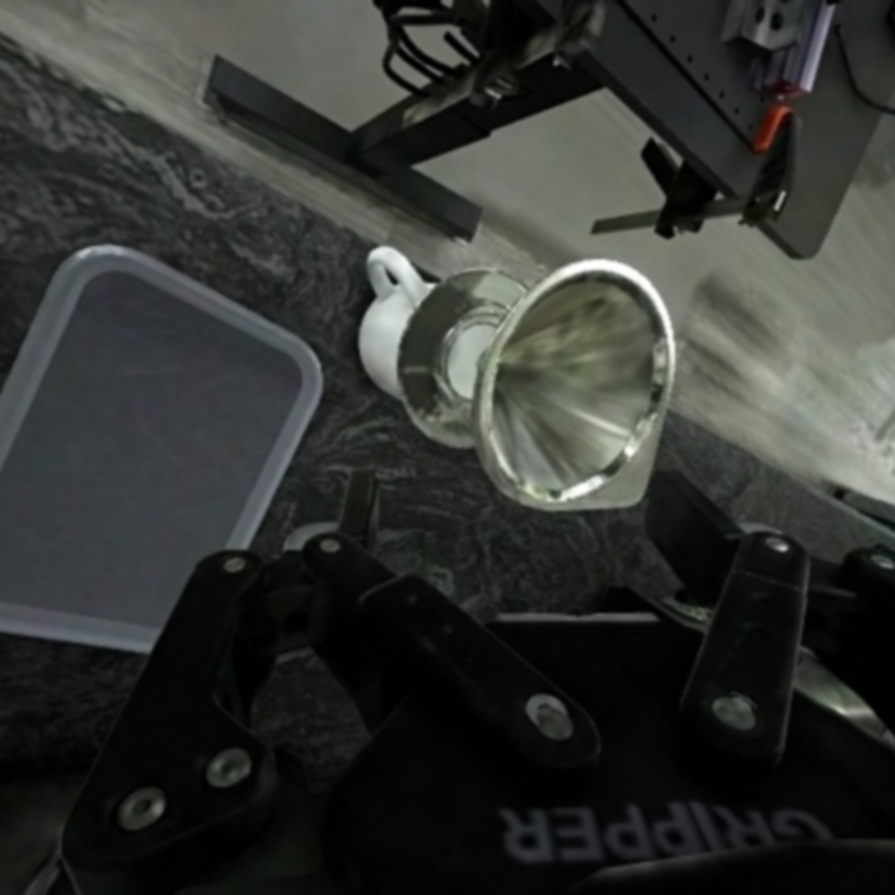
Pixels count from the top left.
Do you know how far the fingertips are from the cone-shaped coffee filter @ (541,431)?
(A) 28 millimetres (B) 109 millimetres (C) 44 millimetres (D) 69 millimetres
B
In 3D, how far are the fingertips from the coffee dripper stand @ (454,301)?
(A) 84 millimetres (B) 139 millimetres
B
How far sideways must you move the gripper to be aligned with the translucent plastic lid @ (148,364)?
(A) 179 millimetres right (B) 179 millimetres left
B
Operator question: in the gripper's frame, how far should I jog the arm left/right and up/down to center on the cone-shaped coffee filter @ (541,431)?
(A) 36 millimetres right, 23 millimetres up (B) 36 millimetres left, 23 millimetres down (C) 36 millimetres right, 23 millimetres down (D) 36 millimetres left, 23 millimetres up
C
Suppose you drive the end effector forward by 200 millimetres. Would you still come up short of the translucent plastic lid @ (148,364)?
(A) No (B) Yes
A
